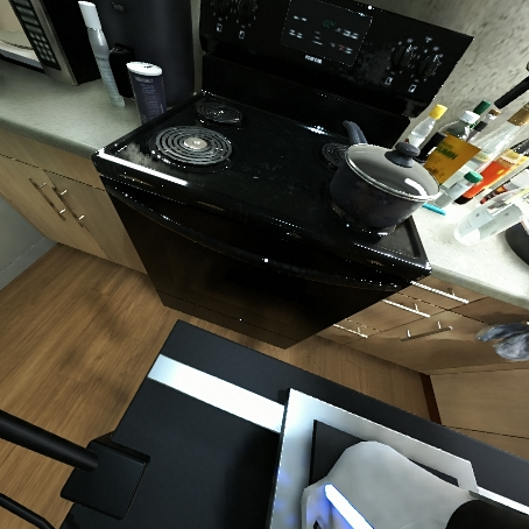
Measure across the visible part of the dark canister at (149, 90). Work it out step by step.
True span ≈ 8.4 cm
Edge pixels: (134, 94), (163, 87)
Apparent span = √((163 - 134)² + (94 - 87)²) = 30 px
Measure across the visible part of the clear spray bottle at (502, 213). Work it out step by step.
True span ≈ 8.6 cm
Edge pixels: (494, 197), (510, 227)
Apparent span = √((510 - 494)² + (227 - 197)²) = 34 px
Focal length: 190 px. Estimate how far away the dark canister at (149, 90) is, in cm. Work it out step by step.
Distance = focal length · true span / apparent span = 190 · 8.4 / 30 = 53.2 cm
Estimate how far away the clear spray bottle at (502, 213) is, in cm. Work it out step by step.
Distance = focal length · true span / apparent span = 190 · 8.6 / 34 = 48.1 cm
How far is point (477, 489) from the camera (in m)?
0.223
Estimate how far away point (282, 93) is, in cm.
67.9
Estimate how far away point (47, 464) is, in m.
0.735
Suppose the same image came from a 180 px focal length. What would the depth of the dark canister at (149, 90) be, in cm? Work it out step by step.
Distance = focal length · true span / apparent span = 180 · 8.4 / 30 = 50.4 cm
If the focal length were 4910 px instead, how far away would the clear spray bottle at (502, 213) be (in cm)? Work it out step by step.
Distance = focal length · true span / apparent span = 4910 · 8.6 / 34 = 1241.9 cm
